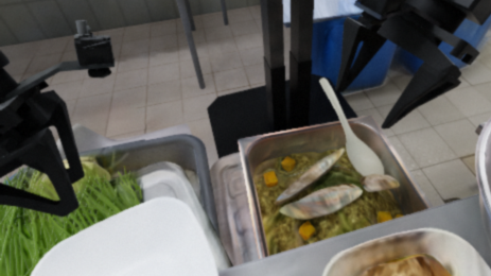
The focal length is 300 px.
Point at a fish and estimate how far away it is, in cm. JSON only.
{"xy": [312, 176], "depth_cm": 46.0}
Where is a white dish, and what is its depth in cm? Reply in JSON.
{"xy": [446, 255], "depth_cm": 28.0}
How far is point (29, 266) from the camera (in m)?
0.433
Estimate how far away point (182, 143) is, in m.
0.629
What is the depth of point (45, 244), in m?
0.462
